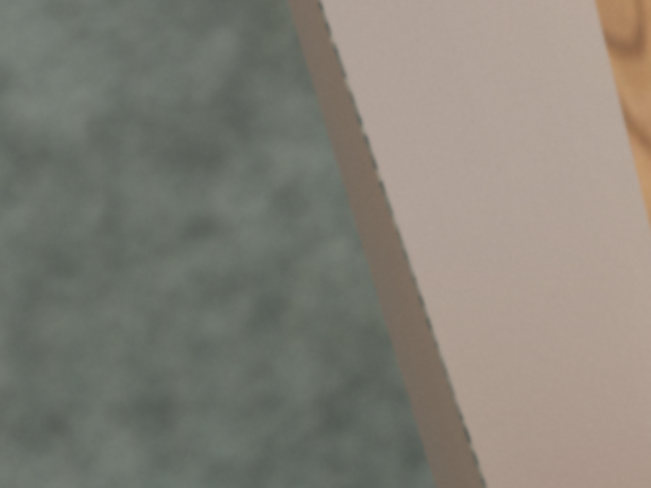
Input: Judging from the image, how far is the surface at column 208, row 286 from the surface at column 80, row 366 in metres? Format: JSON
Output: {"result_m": 0.14}
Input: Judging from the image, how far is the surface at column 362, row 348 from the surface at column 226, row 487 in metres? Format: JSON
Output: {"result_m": 0.19}
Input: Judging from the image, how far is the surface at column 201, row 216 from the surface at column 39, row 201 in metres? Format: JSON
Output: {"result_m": 0.16}
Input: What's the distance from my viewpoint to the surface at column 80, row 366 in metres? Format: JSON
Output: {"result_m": 5.22}
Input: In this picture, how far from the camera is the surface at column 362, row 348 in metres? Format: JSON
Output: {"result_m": 5.18}
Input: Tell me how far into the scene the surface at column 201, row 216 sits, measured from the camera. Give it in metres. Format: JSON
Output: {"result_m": 5.26}
